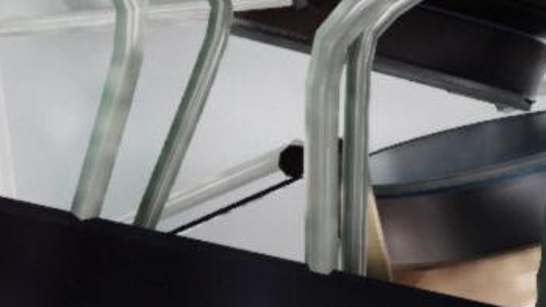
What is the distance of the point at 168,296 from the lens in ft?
0.244

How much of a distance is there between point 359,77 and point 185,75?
7.4 cm

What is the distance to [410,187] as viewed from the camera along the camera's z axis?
0.129 meters

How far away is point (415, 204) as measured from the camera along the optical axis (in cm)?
12.9

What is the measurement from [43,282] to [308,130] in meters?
0.017

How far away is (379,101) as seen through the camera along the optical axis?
0.571 ft

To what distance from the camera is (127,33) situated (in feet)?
0.227

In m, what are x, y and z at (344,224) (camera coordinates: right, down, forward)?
(0.005, 0.005, 0.093)

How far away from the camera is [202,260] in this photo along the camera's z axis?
0.073 meters

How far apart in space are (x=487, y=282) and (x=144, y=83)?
0.057 m

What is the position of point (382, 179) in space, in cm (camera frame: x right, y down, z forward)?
(1.0, 0.2, 13.7)

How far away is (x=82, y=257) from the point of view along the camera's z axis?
0.243 ft

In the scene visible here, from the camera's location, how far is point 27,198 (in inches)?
6.32

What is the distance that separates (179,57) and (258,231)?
0.022 m

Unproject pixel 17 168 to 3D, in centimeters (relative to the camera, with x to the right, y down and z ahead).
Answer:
(-2.9, 0.2, 16.1)

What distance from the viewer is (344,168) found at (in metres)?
0.094
